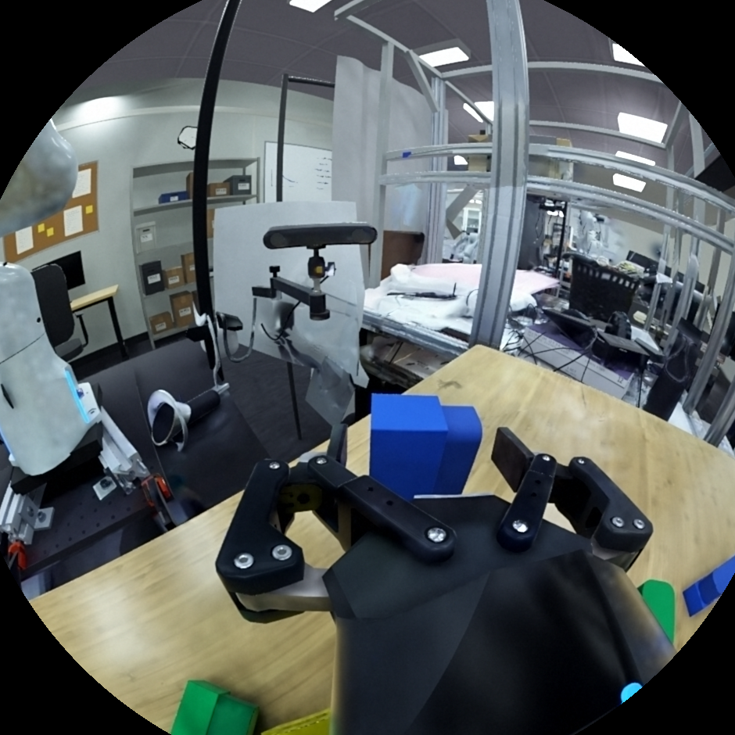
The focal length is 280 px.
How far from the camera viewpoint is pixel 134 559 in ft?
0.473

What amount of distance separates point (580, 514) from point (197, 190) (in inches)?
24.97

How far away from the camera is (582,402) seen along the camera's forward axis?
1.216 feet

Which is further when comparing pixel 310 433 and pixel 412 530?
pixel 310 433

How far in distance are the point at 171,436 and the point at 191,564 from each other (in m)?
0.238

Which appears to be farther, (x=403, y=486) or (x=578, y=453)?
(x=578, y=453)

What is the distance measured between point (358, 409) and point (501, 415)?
1045mm

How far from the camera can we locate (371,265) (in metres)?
1.152

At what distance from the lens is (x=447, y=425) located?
13.8cm

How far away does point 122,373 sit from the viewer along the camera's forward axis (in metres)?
0.488

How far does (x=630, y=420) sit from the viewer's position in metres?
0.319

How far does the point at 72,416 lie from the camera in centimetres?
21.6

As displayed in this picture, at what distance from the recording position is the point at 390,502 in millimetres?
79

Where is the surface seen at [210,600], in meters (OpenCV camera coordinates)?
(-0.116, 0.169, 0.135)

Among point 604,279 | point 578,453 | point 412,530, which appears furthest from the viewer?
point 604,279

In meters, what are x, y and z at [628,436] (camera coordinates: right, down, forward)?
(0.387, 0.100, 0.286)
